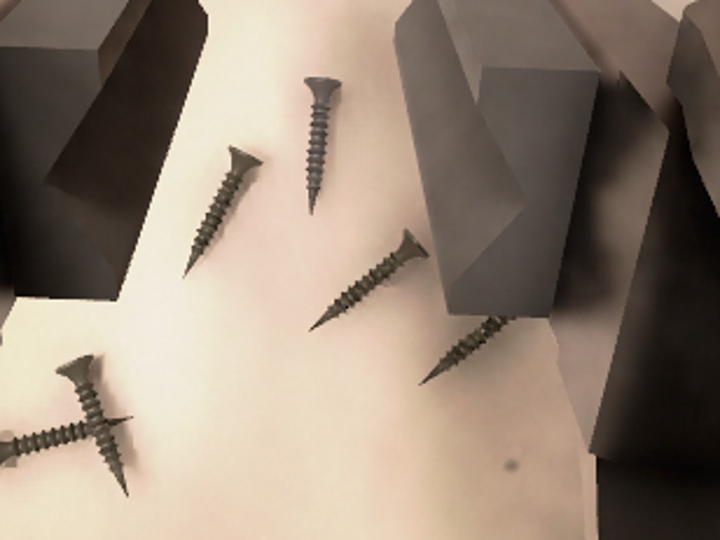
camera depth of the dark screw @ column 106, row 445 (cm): 16.4
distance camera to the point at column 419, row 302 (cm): 17.5
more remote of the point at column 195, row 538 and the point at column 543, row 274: point at column 195, row 538
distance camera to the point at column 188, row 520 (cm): 17.0
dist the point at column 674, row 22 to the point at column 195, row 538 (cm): 13.4
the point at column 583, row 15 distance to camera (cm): 6.6
